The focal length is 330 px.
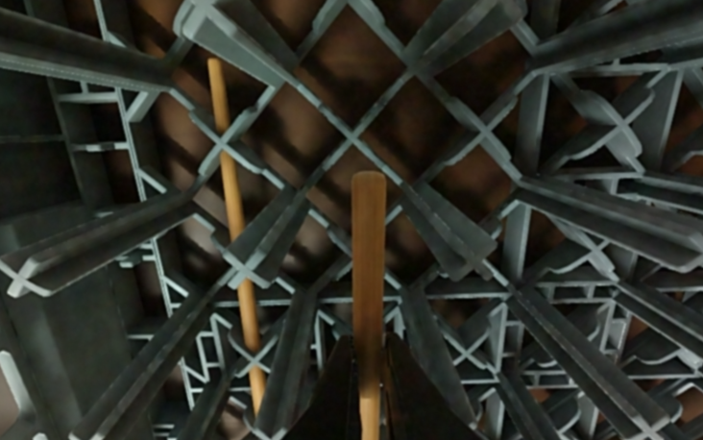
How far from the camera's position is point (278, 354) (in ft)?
0.389

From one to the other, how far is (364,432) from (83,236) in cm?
9.7

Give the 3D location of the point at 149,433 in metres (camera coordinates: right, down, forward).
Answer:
(-0.117, 0.124, 0.186)

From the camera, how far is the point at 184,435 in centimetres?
14.7

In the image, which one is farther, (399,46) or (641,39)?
(399,46)

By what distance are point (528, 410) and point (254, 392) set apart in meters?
0.137

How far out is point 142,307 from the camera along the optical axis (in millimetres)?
184

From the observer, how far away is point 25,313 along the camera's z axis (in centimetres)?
12.3

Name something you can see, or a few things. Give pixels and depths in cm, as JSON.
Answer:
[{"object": "grey dishwasher rack", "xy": [9, 177], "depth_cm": 13.0}]

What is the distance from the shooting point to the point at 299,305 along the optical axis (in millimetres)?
154

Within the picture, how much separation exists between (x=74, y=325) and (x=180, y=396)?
0.092 m

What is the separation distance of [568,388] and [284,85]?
0.224m

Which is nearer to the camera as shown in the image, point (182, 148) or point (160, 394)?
point (182, 148)

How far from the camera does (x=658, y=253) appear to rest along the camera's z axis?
0.084m

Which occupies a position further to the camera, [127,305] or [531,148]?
[127,305]

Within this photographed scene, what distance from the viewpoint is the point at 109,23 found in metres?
0.132

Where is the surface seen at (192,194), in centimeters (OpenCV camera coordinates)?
(-7.2, -1.1, 14.9)

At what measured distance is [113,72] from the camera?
104 mm
